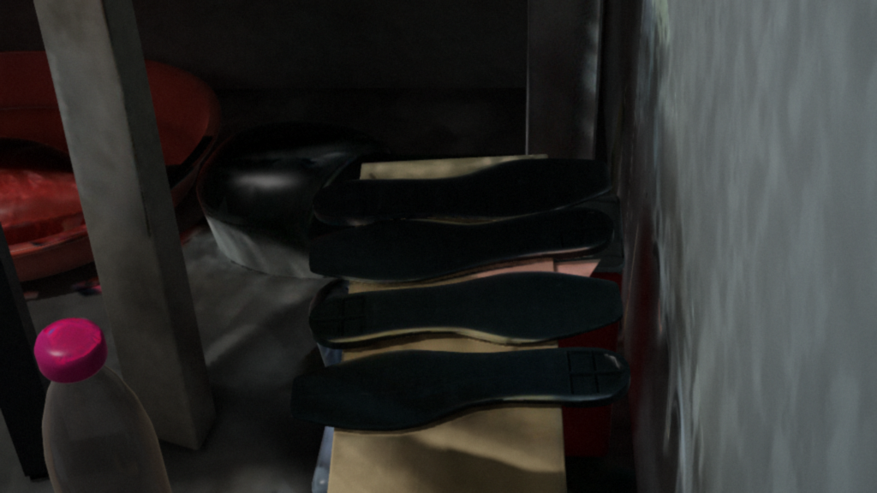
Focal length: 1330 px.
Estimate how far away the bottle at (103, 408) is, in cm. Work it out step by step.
True size ≈ 7.3 cm
Endpoints: (42, 425), (139, 399)
Size in the image = √((139 − 42)² + (425 − 399)²) = 100 px
Depth = focal length × true size ÷ size in the image = 1330 × 7.3 ÷ 100 = 97.1 cm
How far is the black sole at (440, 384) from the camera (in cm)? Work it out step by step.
True size ≈ 24.4 cm
Endpoints: (290, 402), (627, 363)
Size in the image = √((627 − 290)² + (402 − 363)²) = 339 px
Depth = focal length × true size ÷ size in the image = 1330 × 24.4 ÷ 339 = 95.7 cm
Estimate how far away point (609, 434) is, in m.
1.255
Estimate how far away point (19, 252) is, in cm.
141.8
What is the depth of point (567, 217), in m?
1.084
